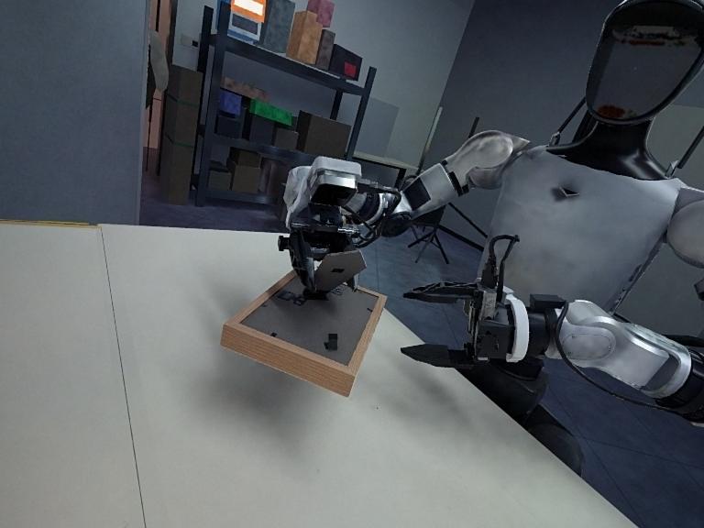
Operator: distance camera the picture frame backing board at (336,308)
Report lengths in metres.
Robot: 0.39 metres
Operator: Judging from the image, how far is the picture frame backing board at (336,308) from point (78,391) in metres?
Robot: 0.25 metres
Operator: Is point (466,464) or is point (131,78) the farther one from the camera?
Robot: point (131,78)
